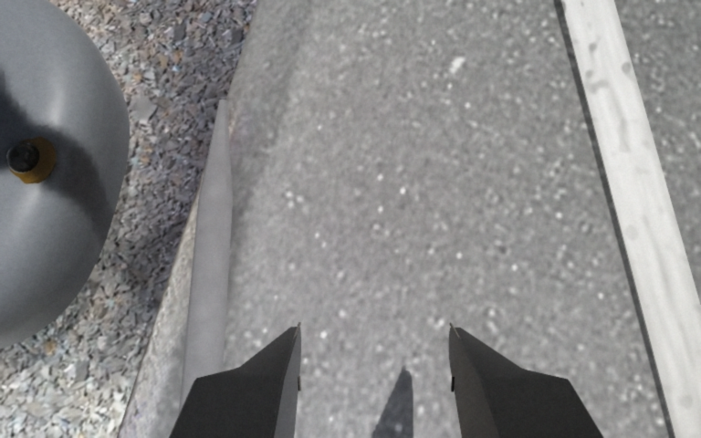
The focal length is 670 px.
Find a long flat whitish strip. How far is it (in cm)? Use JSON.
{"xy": [619, 83], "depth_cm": 16.6}
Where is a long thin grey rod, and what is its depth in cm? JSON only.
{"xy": [213, 193], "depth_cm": 15.4}
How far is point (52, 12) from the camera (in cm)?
97.3
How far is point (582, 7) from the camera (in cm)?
17.2
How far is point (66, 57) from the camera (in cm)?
94.2
